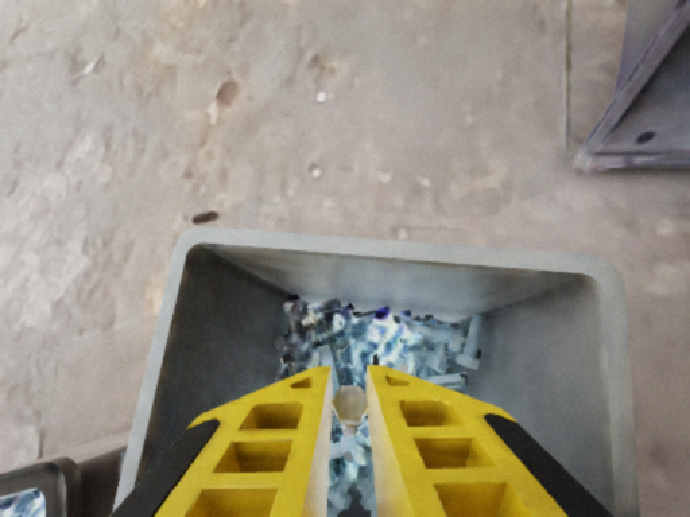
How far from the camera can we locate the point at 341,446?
0.435 feet

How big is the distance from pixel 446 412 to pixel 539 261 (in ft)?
0.15

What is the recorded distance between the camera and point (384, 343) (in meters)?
0.15

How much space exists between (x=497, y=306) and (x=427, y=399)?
77 millimetres

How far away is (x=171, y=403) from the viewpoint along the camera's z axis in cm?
9.5

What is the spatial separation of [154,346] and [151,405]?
0.054ft

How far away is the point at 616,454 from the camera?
71 mm

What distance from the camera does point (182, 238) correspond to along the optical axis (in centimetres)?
10.0

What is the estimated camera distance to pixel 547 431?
0.310ft

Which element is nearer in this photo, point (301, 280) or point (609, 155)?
point (301, 280)

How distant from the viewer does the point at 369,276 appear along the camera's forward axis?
0.359 feet

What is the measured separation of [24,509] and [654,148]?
1.223 feet

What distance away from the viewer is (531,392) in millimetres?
106

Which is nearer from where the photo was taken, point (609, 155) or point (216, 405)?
point (216, 405)

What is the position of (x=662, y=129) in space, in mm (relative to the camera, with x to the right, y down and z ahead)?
(188, -76, 186)

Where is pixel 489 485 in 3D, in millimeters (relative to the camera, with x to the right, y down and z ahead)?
(21, 33, 46)

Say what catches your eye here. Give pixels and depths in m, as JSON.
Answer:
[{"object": "bolt", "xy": [349, 419], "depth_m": 0.088}]

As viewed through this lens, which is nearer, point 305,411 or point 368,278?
point 305,411
